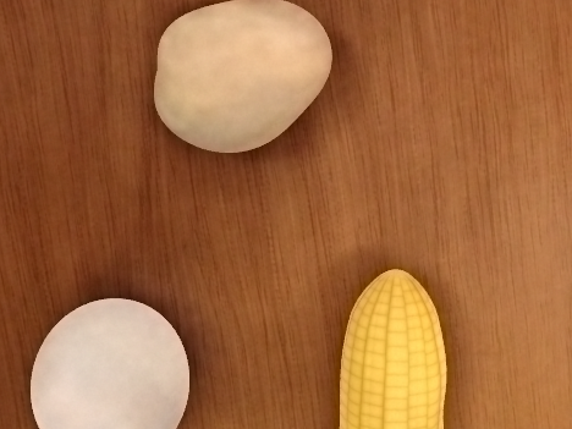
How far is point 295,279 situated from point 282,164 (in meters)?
0.04

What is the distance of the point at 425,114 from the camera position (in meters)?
0.17

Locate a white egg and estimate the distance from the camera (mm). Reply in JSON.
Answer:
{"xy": [100, 377], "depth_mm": 159}

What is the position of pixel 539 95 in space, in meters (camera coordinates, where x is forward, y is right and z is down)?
(0.159, 0.083, -0.039)

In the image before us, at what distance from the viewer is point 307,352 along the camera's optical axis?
0.19m

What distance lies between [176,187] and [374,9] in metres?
0.09

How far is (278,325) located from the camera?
189 millimetres

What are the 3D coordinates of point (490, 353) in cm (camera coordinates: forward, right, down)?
(17.6, 7.1, 4.7)

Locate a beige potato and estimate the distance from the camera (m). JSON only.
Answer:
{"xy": [237, 99], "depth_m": 0.146}

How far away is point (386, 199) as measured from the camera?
0.17 metres

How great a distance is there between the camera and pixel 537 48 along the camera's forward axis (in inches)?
6.17

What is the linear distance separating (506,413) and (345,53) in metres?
0.13

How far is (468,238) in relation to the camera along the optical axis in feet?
0.56

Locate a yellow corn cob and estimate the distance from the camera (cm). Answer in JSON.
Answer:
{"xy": [384, 421], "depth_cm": 15.2}

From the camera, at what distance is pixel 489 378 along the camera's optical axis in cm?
17.8

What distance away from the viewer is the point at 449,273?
0.17 meters
